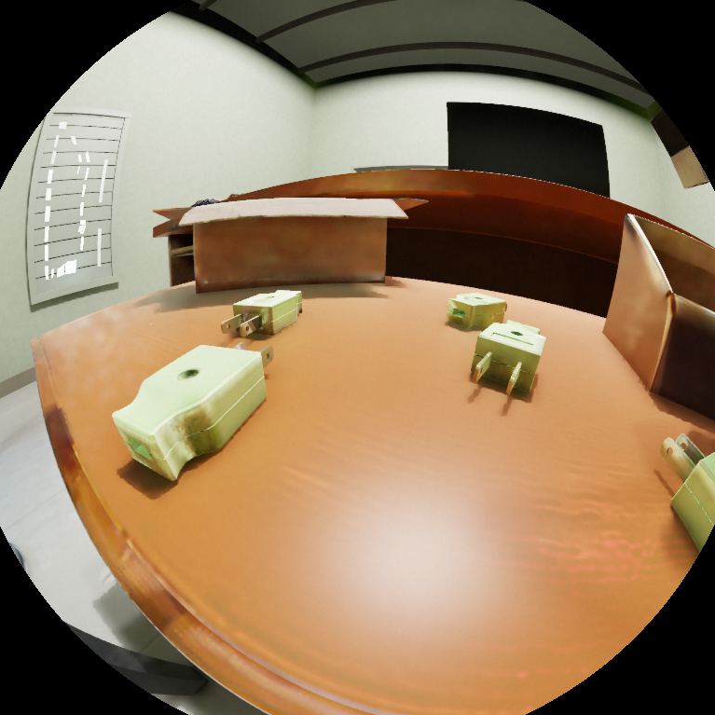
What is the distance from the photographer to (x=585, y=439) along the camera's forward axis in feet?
0.211

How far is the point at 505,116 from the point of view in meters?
0.498

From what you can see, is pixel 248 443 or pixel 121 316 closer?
pixel 248 443

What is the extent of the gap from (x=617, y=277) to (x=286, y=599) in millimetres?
290

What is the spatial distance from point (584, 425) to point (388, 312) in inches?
5.55

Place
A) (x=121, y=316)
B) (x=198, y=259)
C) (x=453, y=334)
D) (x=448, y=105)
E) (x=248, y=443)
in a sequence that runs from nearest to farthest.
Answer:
(x=248, y=443) < (x=453, y=334) < (x=121, y=316) < (x=198, y=259) < (x=448, y=105)

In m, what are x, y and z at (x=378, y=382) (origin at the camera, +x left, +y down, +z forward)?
(-0.008, 0.009, 0.099)

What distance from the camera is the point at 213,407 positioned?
5.9cm

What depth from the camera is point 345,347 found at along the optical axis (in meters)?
0.128

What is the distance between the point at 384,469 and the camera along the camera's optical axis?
0.200 ft

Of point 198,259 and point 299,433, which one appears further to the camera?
point 198,259

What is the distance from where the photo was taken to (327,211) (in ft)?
0.714

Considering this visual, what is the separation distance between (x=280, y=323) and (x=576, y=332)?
0.742 ft

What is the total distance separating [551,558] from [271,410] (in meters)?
0.084

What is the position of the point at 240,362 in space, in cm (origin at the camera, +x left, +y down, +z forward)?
(3.4, 0.1, 7.4)

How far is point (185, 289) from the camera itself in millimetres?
295

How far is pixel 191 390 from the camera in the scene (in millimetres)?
59
